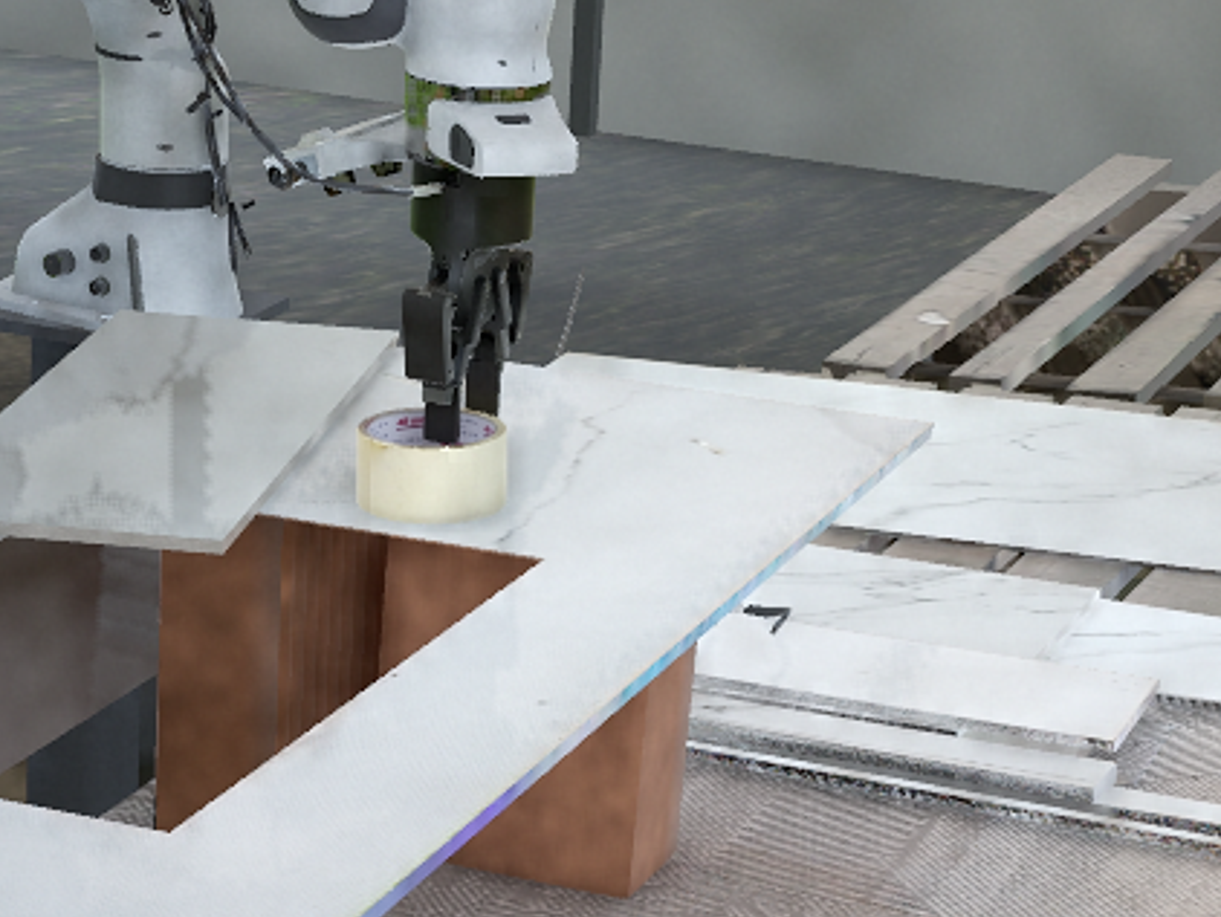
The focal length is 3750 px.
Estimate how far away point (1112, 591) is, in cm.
316.6
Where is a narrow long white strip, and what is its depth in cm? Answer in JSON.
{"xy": [692, 753], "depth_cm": 267.0}
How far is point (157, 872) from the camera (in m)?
1.739
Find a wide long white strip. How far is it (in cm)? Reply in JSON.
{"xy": [1147, 814], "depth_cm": 260.2}
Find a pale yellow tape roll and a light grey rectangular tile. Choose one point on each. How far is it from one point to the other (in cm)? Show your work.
Pale yellow tape roll: at (452, 487), depth ≈ 225.2 cm
Light grey rectangular tile: at (125, 397), depth ≈ 245.6 cm
Difference across the image ≈ 23.5 cm
Depth difference = 245.6 − 225.2 = 20.4 cm
Total distance = √(difference across the image² + depth difference²) = √(23.5² + 20.4²) = 31.1 cm
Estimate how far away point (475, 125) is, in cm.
220.6
